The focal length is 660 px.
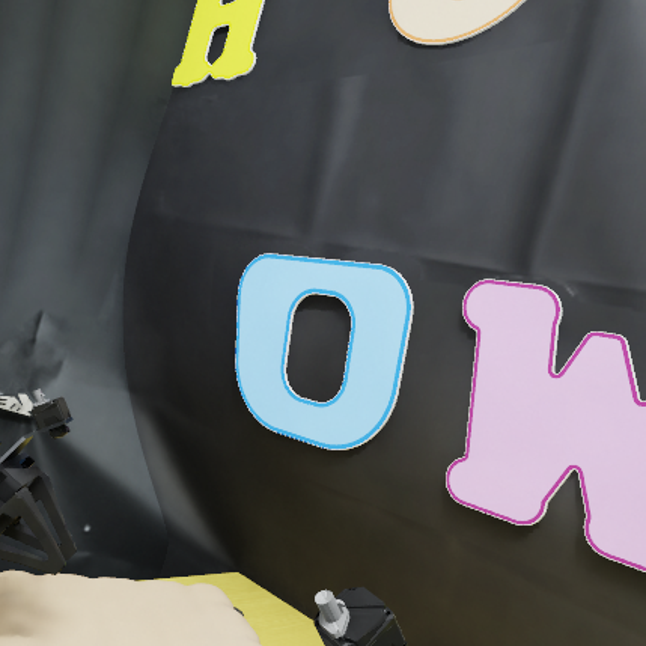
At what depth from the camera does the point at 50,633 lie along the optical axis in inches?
23.31

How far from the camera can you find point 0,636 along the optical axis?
1.862 ft

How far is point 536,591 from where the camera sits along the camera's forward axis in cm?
82.4

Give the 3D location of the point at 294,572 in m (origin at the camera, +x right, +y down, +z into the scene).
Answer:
(-0.053, 0.454, 1.154)

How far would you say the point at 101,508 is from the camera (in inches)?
51.22

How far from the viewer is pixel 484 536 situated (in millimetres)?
861

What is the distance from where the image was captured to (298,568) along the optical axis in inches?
44.87

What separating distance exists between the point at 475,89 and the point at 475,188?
0.450ft

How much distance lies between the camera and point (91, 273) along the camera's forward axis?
127.2cm

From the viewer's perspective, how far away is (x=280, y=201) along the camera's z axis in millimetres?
1100

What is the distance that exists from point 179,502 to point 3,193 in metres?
0.697

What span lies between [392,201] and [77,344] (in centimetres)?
67.7

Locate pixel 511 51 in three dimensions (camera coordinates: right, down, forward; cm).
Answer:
(23.1, -33.8, 92.3)

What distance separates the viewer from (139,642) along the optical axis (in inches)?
24.38

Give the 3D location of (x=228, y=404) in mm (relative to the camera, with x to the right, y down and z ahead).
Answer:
(-172, 147, 1156)
